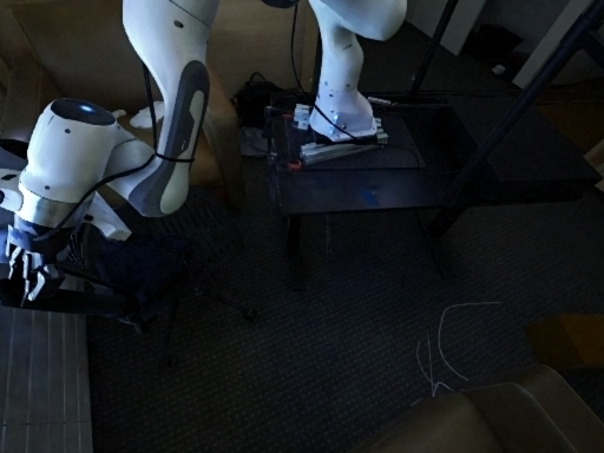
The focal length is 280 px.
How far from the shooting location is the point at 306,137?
3.209 feet

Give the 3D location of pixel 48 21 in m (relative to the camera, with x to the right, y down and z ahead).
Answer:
(-1.017, -0.823, 1.136)

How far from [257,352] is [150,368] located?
0.449m

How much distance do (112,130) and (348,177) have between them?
0.655 meters

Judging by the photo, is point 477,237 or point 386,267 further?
point 477,237

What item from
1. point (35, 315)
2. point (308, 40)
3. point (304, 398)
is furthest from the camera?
point (308, 40)

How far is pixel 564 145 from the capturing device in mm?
954

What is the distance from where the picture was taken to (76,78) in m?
1.252

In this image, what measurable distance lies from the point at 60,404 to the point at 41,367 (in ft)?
0.422

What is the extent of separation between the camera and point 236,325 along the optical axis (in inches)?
51.99

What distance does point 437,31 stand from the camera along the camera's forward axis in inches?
39.45

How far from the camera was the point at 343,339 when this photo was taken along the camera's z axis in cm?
132.8

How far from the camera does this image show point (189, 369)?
47.31 inches

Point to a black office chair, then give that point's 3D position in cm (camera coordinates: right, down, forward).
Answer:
(110, 303), at (-43.1, 17.4, 63.5)

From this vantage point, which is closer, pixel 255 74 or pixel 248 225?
pixel 248 225

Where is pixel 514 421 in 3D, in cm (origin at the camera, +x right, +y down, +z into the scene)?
(53.3, 48.8, 70.7)

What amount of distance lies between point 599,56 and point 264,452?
1425 mm

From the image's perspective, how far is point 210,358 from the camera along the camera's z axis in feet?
4.048
